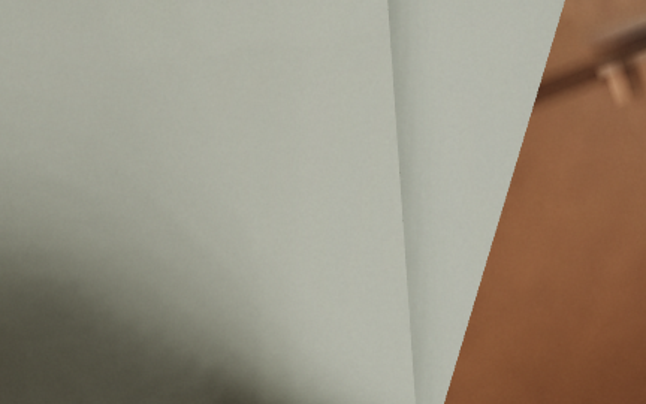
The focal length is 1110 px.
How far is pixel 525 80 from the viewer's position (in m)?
0.094

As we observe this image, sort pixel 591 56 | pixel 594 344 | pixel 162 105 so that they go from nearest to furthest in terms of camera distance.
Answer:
pixel 162 105
pixel 591 56
pixel 594 344

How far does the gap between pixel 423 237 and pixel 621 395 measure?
0.091m

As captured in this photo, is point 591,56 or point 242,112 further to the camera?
point 591,56

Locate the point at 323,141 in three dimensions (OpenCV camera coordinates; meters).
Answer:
(0.000, -0.005, 0.093)

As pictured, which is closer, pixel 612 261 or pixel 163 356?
pixel 163 356

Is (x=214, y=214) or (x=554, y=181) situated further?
(x=554, y=181)

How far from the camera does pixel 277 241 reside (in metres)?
0.097

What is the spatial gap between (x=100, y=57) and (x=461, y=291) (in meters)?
0.039

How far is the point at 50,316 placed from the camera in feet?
0.327

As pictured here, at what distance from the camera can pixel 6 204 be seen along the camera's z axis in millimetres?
95

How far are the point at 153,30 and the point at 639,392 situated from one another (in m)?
0.119

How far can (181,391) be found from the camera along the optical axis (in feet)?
0.339

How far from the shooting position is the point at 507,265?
0.167m

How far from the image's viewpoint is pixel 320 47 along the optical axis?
8.9 cm

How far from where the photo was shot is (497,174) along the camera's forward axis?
0.097 m

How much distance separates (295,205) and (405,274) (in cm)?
1.2

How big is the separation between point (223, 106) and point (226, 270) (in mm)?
15

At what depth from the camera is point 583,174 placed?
6.30 inches

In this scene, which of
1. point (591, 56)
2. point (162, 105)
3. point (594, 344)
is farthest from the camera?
point (594, 344)

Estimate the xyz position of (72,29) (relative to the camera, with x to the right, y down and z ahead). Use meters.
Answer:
(-0.020, -0.014, 0.088)

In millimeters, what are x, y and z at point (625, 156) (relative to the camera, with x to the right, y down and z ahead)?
(44, -7, 159)
